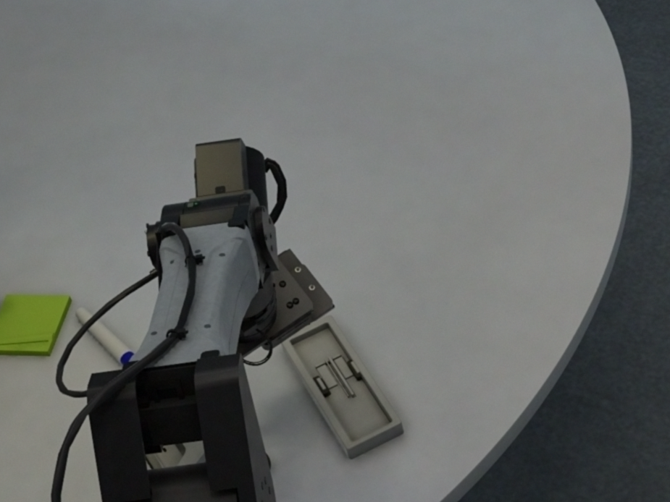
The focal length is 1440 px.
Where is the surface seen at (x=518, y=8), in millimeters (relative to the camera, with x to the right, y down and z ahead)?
(225, -297, 1762)

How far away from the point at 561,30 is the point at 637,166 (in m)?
0.891

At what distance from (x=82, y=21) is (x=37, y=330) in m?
0.552

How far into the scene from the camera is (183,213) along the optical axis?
103.3 cm

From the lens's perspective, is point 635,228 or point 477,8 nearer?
point 477,8

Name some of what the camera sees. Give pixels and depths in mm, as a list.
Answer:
- grey plastic tray [321, 364]: 1411 mm
- white marker [114, 345]: 1471 mm

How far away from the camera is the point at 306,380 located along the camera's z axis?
139.1cm

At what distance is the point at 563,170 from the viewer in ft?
5.096

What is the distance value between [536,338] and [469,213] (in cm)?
19.2

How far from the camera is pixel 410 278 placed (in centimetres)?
148.5

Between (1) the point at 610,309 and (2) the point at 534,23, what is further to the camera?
(1) the point at 610,309

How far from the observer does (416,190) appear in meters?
1.573

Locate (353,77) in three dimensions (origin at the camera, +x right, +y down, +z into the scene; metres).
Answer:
(0.022, -0.208, 1.728)

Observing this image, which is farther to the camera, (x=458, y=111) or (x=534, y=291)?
(x=458, y=111)

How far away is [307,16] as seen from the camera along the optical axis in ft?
5.995

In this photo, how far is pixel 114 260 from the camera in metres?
1.582

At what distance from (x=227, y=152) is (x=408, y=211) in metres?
0.470

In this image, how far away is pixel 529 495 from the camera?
6.980 ft
